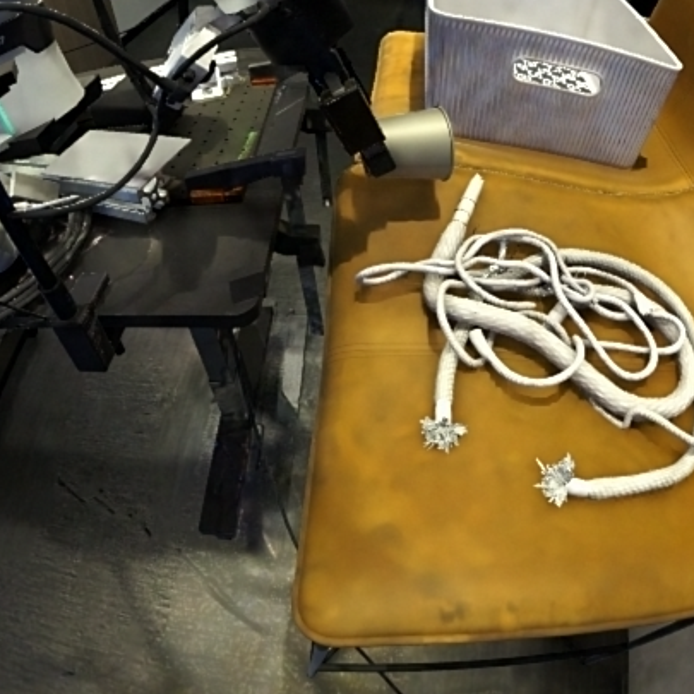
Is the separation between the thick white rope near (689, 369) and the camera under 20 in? Yes.
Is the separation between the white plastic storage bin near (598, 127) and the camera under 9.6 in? No.
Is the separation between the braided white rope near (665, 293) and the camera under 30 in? Yes.
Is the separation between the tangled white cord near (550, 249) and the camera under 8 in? No.
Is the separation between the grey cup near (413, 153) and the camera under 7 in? No.
